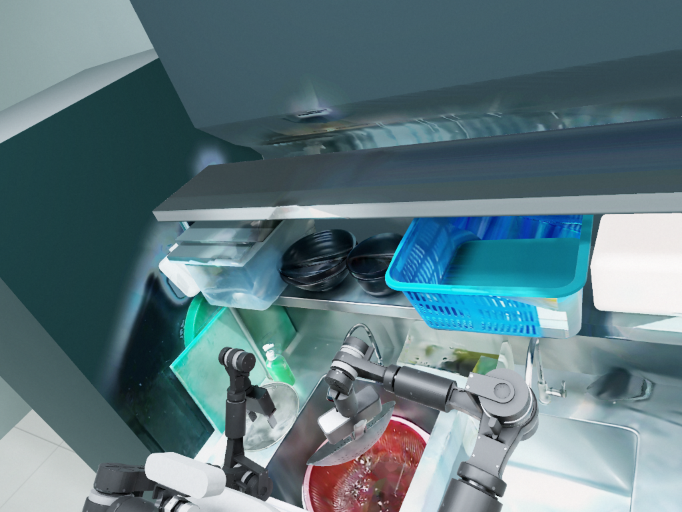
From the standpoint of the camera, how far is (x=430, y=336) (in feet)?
5.579

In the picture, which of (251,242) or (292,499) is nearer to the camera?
(251,242)

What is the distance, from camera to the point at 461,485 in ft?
2.546

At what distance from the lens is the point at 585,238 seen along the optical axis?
100.8 cm

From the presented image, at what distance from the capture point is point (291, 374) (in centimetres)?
184.8

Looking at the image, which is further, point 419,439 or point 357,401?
point 419,439

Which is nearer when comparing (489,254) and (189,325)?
(489,254)

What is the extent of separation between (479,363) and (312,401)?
58.9cm

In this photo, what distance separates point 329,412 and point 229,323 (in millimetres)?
703

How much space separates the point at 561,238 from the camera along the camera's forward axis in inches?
50.56

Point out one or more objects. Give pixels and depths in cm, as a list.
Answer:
- tap (534, 344): 127.8 cm

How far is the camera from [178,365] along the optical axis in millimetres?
1594

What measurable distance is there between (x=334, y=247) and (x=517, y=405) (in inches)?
33.54

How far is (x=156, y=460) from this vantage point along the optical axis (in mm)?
904

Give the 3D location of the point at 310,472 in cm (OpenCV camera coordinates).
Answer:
(-10.2, 72.4, 175.4)

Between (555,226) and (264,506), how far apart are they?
91.0 cm

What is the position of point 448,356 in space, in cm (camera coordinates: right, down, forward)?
(34.3, 32.0, 167.2)

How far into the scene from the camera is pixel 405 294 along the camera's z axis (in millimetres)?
1122
